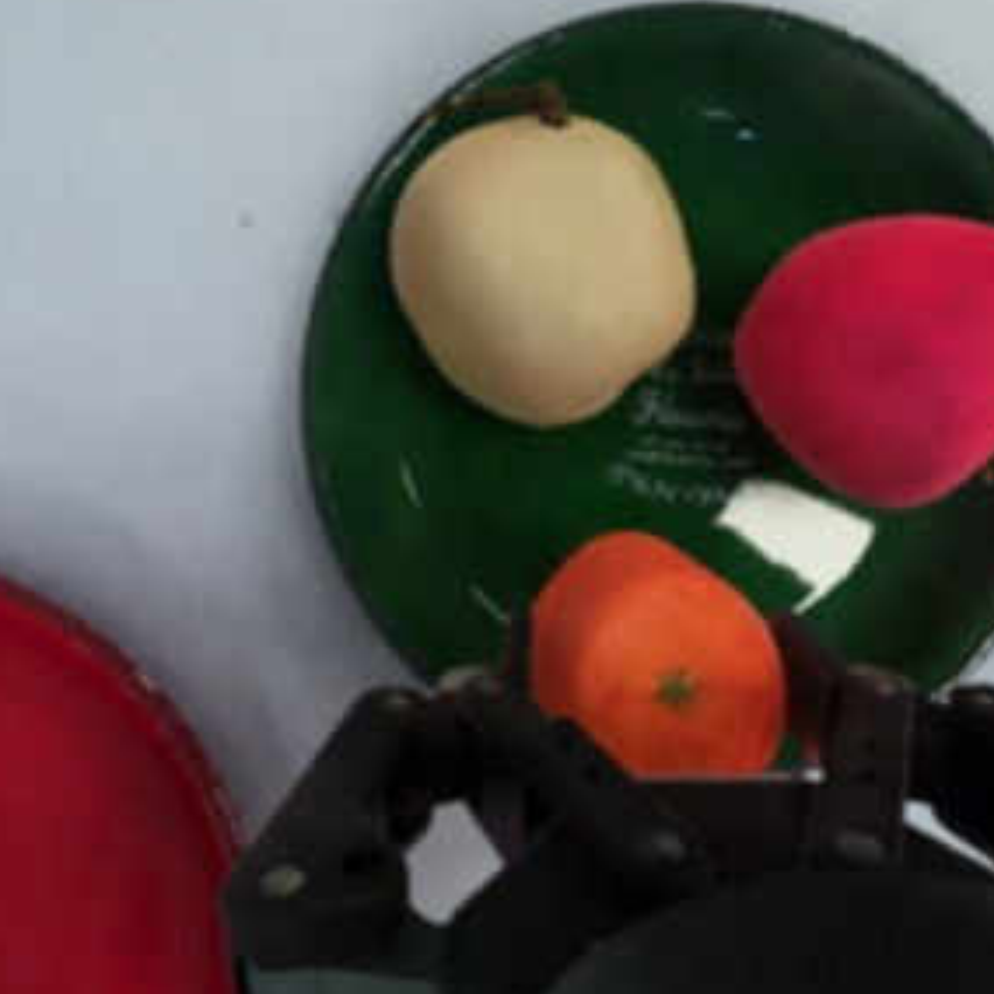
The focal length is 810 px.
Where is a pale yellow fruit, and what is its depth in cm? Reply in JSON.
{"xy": [526, 225], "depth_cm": 19.8}
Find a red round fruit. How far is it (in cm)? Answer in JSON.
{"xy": [925, 309], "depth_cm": 18.0}
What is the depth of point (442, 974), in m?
0.098
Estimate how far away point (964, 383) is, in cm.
18.1
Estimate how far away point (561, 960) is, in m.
0.096
